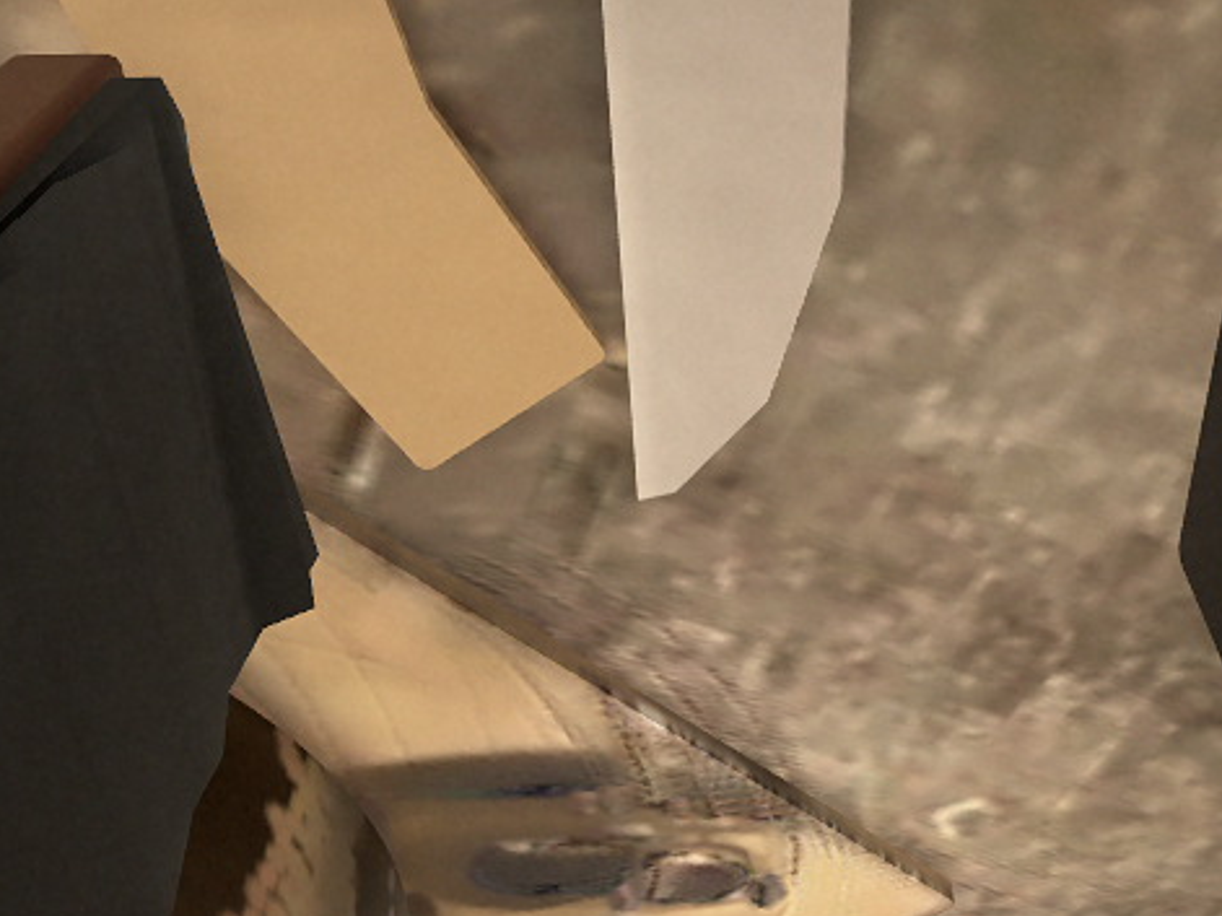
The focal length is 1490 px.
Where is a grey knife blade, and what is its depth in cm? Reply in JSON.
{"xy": [766, 99], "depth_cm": 11.5}
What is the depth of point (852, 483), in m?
0.146
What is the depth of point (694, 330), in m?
0.130
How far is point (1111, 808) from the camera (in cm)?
18.4
